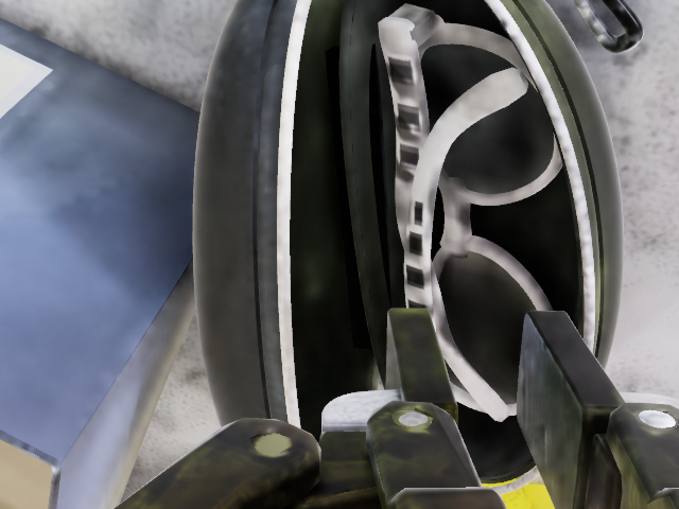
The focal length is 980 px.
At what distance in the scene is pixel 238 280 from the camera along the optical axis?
0.201 m

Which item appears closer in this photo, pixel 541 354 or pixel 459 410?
pixel 541 354

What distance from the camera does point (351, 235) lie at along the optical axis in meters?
0.277

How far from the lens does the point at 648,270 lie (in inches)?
10.76

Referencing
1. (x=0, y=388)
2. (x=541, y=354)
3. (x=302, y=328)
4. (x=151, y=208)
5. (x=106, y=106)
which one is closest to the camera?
(x=541, y=354)

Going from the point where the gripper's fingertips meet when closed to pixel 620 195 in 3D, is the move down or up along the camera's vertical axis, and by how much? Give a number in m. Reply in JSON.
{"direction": "up", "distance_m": 0.032}

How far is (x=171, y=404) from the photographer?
360mm

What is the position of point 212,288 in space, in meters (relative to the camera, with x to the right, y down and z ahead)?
(-0.027, 0.007, 0.207)

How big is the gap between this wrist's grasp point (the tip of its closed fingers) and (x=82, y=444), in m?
0.082

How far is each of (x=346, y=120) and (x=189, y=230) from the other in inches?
1.90

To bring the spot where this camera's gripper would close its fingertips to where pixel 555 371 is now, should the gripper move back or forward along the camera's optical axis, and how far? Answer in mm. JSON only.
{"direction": "back", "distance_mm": 23}

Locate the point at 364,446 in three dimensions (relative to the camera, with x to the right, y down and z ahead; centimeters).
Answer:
(0.3, 2.6, 13.1)

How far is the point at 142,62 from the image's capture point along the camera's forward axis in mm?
273

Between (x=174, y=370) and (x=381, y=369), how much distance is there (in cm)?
9.0

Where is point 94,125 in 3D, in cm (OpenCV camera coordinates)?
(-6.4, -3.4, 25.6)

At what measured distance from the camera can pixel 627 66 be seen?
0.785 ft

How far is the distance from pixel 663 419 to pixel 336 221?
16.3 cm

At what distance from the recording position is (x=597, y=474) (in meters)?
0.134

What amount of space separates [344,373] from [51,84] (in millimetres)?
123

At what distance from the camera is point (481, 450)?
0.297 m

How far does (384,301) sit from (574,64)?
0.103 metres

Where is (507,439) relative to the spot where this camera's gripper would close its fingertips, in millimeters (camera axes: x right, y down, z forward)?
(27, 36, 118)

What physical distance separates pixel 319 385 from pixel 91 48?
0.122m

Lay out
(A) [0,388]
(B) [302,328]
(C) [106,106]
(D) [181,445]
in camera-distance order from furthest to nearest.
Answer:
(D) [181,445] > (B) [302,328] > (C) [106,106] > (A) [0,388]

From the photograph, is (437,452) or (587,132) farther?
(587,132)

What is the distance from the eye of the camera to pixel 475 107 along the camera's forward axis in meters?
0.220

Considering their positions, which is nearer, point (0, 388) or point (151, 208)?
point (0, 388)
